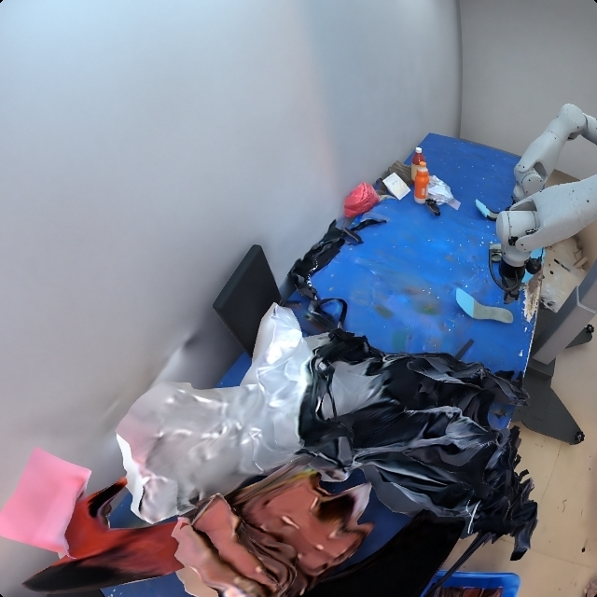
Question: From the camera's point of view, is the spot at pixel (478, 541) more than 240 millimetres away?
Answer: Yes.

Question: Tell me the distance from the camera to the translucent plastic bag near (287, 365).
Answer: 695 millimetres.

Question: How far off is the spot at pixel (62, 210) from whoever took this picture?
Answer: 396 millimetres.

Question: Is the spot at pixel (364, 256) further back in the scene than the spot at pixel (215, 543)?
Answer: Yes.

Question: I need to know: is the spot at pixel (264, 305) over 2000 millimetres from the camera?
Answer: No.

